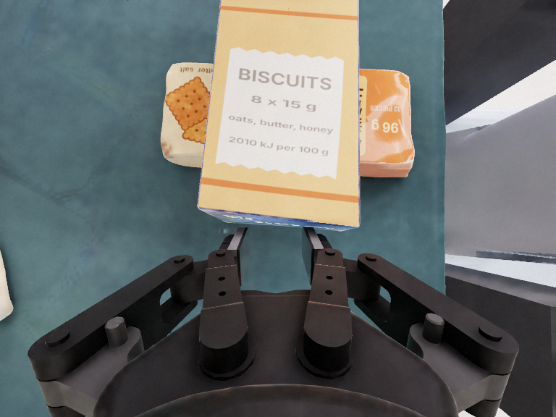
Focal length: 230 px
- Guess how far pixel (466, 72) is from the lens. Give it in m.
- Estimated at 0.413 meters.
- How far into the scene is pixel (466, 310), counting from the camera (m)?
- It's 0.075 meters away.
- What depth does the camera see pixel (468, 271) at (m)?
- The camera is 0.450 meters from pixel (468, 271).
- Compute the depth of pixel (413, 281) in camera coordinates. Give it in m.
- Approximately 0.091 meters.
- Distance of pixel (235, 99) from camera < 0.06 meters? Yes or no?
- no
